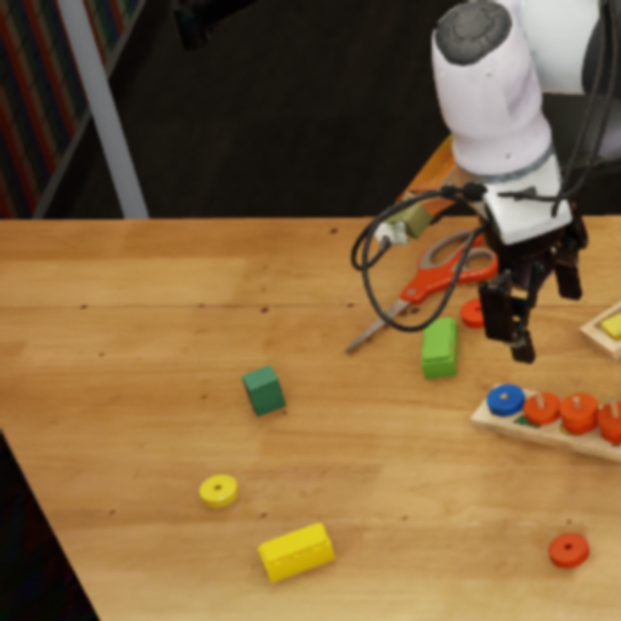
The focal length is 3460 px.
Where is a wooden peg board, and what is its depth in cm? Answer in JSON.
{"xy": [559, 439], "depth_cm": 322.4}
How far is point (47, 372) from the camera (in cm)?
347.5
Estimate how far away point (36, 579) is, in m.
2.941
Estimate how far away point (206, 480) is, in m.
3.281
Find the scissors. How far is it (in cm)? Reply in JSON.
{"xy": [423, 288], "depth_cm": 344.1}
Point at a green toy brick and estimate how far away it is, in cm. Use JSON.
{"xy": [441, 352], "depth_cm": 333.5}
